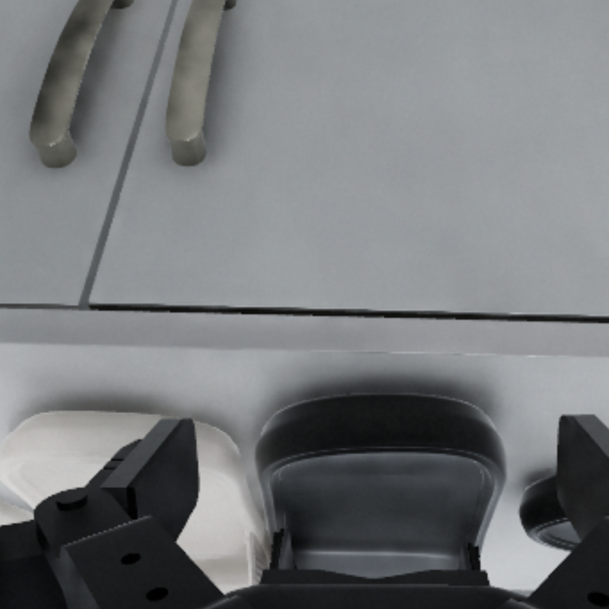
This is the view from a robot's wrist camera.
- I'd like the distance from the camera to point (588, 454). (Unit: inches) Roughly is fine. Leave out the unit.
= 5
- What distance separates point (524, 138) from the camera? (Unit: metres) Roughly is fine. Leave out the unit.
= 0.21
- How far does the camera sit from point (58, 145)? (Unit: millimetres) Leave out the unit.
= 197
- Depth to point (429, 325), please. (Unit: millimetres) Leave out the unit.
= 167
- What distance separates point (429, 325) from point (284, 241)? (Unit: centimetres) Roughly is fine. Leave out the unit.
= 5
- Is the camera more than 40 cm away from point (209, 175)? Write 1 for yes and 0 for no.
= 0
